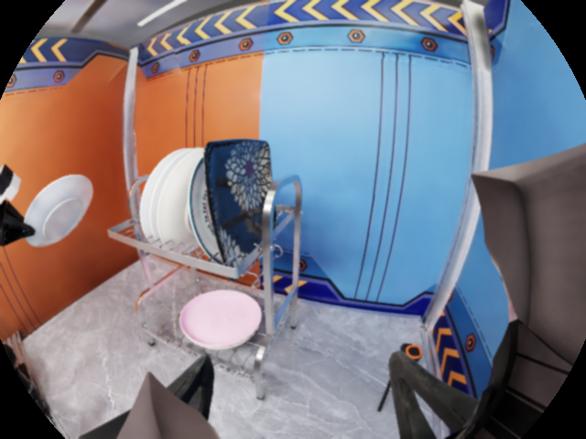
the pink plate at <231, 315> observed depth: 48.7 cm
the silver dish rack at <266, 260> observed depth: 29.3 cm
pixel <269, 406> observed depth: 32.1 cm
